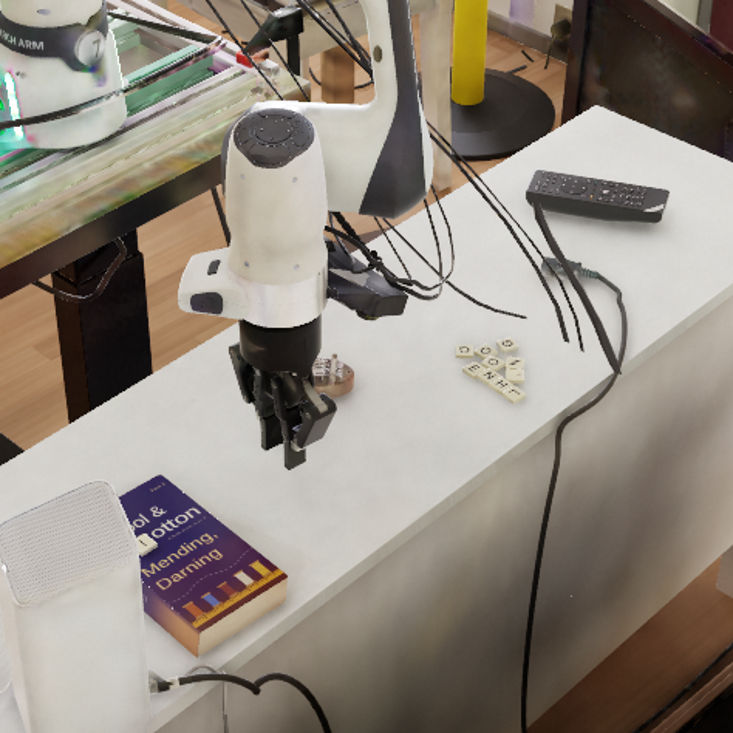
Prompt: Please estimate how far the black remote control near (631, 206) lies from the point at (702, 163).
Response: 18 cm

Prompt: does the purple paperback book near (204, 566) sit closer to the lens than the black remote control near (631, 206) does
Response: yes

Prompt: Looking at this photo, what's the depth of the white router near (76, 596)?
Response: 140 cm

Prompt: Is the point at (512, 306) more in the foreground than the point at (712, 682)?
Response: yes

